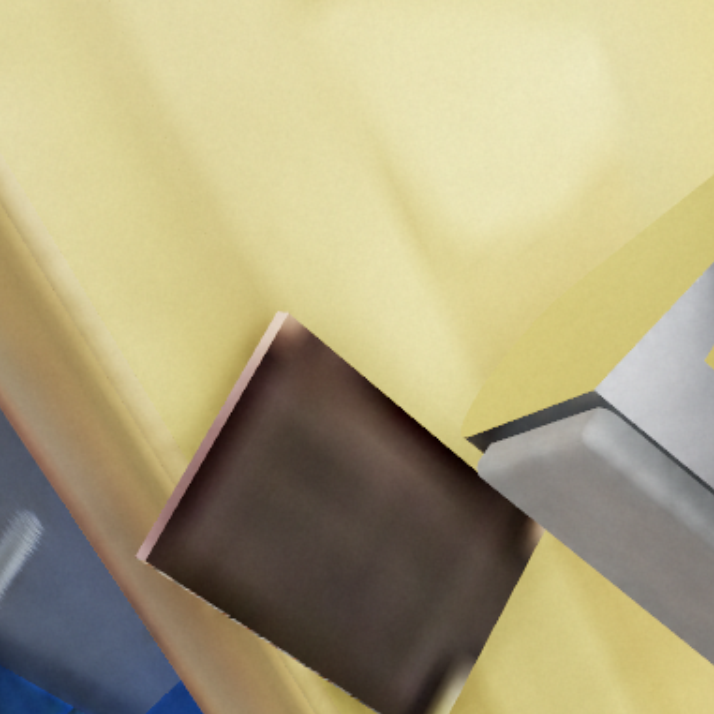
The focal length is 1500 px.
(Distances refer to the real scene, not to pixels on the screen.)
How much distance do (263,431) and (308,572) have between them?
0.043ft

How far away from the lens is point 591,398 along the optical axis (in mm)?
91

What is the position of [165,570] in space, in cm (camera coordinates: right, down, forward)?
(-1.5, 1.7, 11.7)

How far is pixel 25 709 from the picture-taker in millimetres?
964

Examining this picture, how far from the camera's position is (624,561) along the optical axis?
0.342 feet

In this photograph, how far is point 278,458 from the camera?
12.3 centimetres

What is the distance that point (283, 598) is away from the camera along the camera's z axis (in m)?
0.124

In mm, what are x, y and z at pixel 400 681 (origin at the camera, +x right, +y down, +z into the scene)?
(4, 29, 133)

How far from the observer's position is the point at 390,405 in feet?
0.425

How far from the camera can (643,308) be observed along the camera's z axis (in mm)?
94

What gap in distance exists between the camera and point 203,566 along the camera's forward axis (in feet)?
0.390

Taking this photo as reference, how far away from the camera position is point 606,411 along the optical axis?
0.091 metres

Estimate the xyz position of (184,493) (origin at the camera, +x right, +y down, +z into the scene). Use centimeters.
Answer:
(-1.4, 1.1, 11.7)
